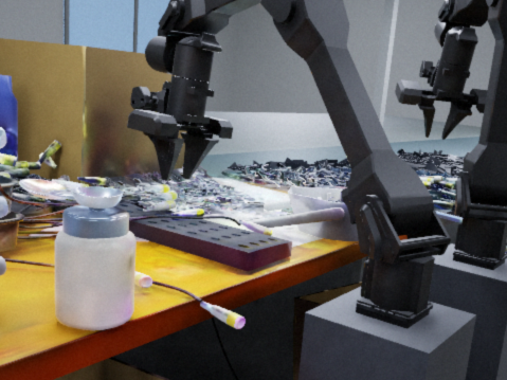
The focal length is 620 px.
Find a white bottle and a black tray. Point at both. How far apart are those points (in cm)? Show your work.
White bottle: at (82, 288), depth ≈ 53.5 cm
Black tray: at (227, 251), depth ≈ 76.7 cm
Offset in the image plane ≈ 9.7 cm
Depth offset = 76.7 - 53.5 = 23.2 cm
Straight-line distance = √(offset in the image plane² + depth offset²) = √(9.7² + 23.2²) = 25.1 cm
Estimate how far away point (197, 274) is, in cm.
73.1
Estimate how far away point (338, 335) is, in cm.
63.4
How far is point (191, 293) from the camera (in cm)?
65.1
